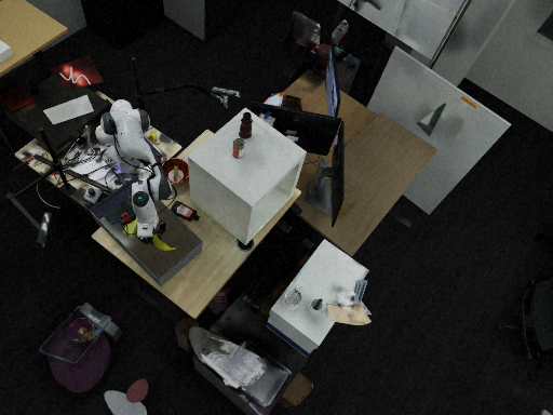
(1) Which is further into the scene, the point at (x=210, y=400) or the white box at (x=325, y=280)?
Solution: point at (x=210, y=400)
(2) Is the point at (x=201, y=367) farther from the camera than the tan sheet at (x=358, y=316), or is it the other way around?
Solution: point at (x=201, y=367)
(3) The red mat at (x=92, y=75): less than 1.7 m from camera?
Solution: nope
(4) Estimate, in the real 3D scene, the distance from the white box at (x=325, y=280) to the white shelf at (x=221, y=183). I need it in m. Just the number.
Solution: 0.78
